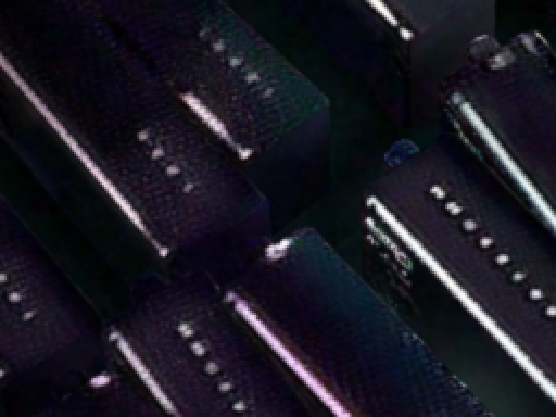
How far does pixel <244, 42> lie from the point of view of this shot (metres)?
about 1.53 metres
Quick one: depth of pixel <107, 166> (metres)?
about 1.50 metres
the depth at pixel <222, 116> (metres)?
about 1.51 metres
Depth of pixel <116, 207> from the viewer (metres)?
about 1.50 metres
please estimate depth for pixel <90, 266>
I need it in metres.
about 1.56 metres
